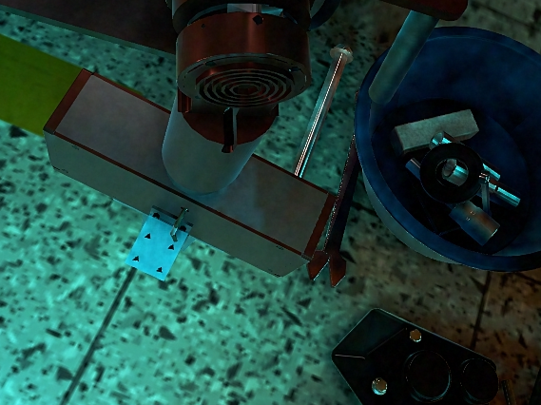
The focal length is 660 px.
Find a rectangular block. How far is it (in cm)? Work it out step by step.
Position in the image: (426, 130)
Opposite edges: (390, 143), (475, 121)
Apparent span = √((475 − 390)² + (143 − 121)²) = 88 px
True span ≈ 9.2 cm
Distance from the camera = focal length × true span ÷ apparent span = 660 × 9.2 ÷ 88 = 69.0 cm
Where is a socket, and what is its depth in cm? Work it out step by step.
Position in the image: (476, 221)
Opposite edges: (461, 228), (479, 207)
Apparent span = √((479 − 461)² + (228 − 207)²) = 28 px
True span ≈ 2.5 cm
Distance from the camera = focal length × true span ÷ apparent span = 660 × 2.5 ÷ 28 = 58.9 cm
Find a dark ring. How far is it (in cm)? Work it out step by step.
Position in the image: (454, 152)
Opposite edges: (451, 142), (451, 204)
Apparent span = 204 − 142 = 62 px
True span ≈ 6.0 cm
Distance from the camera = focal length × true span ÷ apparent span = 660 × 6.0 ÷ 62 = 63.9 cm
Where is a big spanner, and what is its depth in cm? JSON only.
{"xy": [332, 241], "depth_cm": 61.2}
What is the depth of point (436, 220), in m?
0.628
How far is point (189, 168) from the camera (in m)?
0.318
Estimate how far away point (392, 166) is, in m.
0.661
